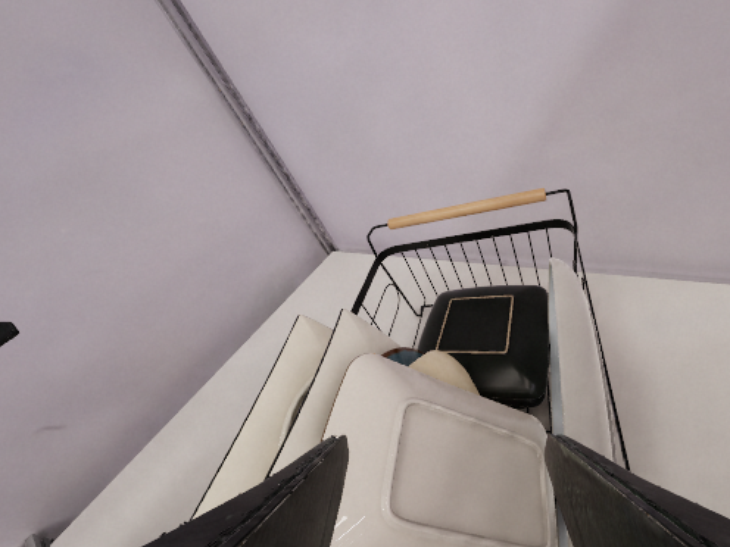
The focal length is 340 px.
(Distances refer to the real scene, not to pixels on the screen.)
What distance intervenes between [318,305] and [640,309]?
25.33 inches

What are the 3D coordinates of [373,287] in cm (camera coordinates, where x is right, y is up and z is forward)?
(3.7, -3.6, 78.9)

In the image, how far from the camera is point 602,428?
202 millimetres

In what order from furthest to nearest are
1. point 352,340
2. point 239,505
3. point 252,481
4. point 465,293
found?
point 465,293 → point 352,340 → point 252,481 → point 239,505

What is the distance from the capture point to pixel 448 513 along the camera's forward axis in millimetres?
255

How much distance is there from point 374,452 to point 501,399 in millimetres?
219

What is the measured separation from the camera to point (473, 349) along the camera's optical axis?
1.467 feet

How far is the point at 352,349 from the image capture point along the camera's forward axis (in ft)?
1.16

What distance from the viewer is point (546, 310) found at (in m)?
0.45

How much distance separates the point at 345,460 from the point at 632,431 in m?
0.41

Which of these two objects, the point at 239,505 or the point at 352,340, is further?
the point at 352,340

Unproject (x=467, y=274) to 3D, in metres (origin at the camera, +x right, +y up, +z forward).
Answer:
(0.222, -0.007, 0.669)

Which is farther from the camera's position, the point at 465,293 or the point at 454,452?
the point at 465,293

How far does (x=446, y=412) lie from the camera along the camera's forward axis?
290 millimetres

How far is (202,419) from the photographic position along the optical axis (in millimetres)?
732

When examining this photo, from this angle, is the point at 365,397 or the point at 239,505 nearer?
the point at 239,505

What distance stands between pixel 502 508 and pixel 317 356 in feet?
0.73

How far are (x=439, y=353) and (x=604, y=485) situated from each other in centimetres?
32.0

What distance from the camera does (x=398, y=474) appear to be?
255mm

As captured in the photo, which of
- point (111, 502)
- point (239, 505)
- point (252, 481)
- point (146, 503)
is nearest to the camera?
point (239, 505)

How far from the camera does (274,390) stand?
0.35 metres

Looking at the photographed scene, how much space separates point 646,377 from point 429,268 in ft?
1.46

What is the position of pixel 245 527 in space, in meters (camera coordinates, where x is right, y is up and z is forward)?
(-0.017, -0.041, 0.064)
